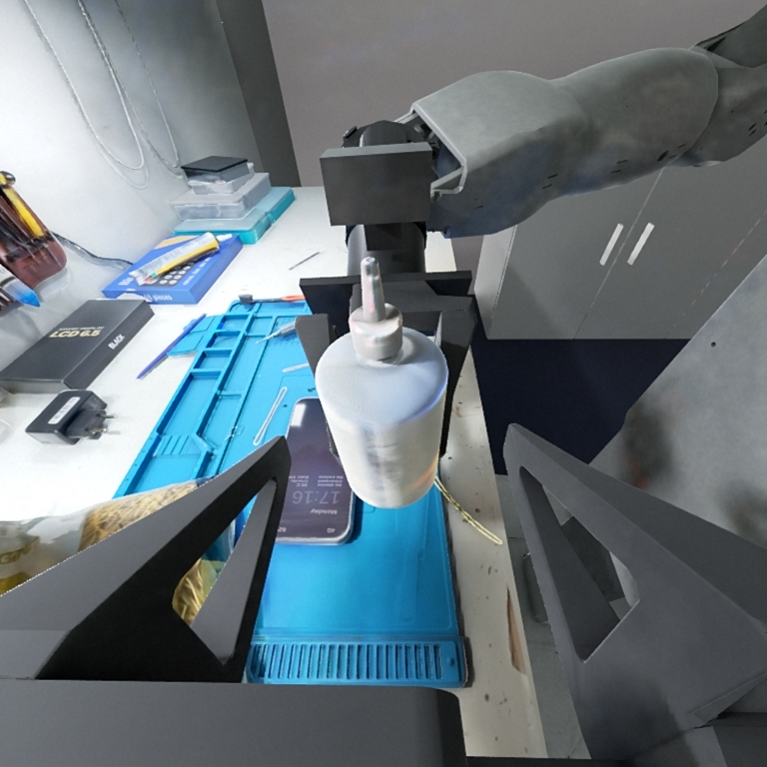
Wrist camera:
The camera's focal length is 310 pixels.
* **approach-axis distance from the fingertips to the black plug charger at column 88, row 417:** 17 cm.
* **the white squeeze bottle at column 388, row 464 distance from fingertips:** 3 cm.
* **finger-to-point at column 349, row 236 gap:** 17 cm.
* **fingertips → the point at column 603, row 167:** 33 cm.
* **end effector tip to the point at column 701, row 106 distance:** 42 cm.
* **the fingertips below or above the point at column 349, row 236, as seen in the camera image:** Below.
